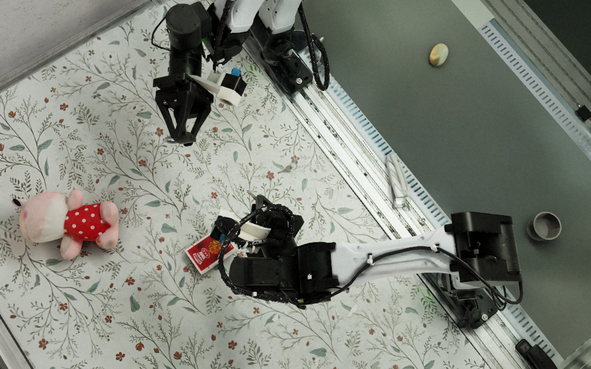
Using depth, how far is the small grey cup at pixel <544, 221> from the surface at <455, 233>?
565 mm
Find the distance between the surface at <380, 197> and the camera.
1250 mm
What's the camera's distance to the surface at <204, 219>?
1213 mm
Distance, the white stapler at pixel <399, 202> to the pink plush toy at pixel <75, 221>?
642 mm
Need depth of the pink plush toy at pixel <75, 221> from the camera.
1128 mm
